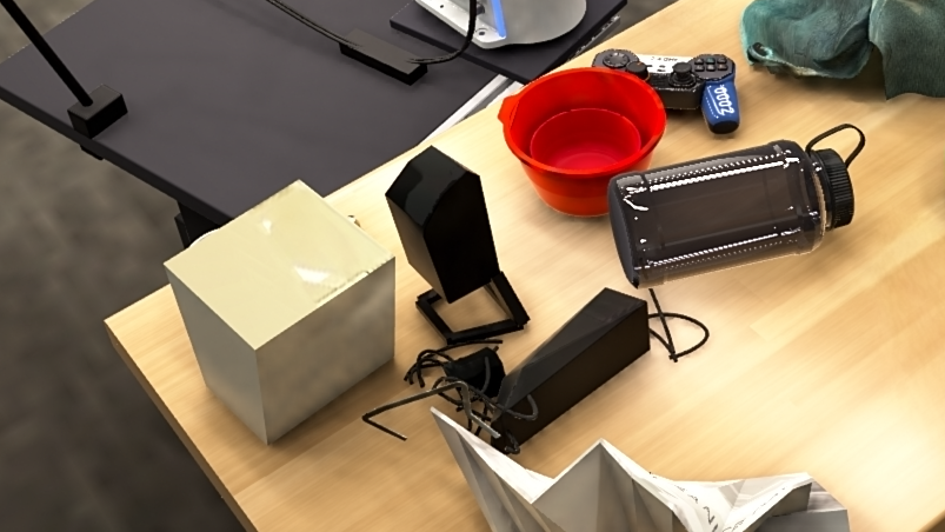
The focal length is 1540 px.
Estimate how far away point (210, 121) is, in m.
1.884
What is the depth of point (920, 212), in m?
1.363
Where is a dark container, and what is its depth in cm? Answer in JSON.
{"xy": [646, 210], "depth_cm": 126.9}
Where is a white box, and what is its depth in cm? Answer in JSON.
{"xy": [270, 345], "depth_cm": 113.4}
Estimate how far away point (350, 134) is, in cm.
183.8
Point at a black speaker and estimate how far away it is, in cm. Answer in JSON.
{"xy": [446, 238], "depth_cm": 123.5}
